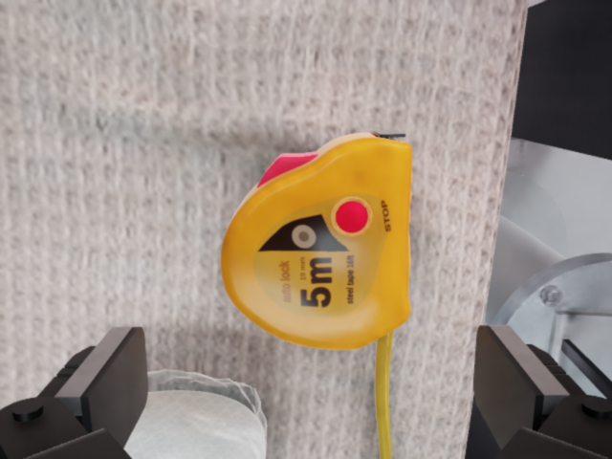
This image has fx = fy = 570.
> what is distance of the yellow tape measure at x=327, y=233 to the camera
About 18.7 cm.
> What distance is the surface at x=285, y=270 from the camera at?
About 19.1 cm.
> In terms of depth, which comes first from the camera: the surface at x=63, y=405 or the surface at x=93, y=353?
The surface at x=63, y=405.
> At what distance from the camera does the surface at x=397, y=183 appear?
About 18.4 cm.
> Give me the depth of the surface at x=404, y=255.
About 19.0 cm.
